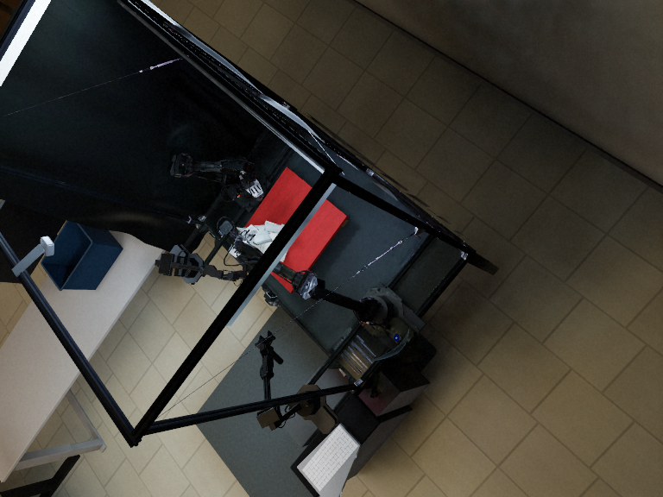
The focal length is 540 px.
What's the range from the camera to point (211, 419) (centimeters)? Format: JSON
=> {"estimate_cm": 146}
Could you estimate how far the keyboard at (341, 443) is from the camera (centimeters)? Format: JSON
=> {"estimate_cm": 261}
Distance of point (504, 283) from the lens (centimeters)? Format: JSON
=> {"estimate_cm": 288}
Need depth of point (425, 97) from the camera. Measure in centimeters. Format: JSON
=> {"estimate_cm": 322}
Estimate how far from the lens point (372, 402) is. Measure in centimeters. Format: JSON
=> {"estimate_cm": 259}
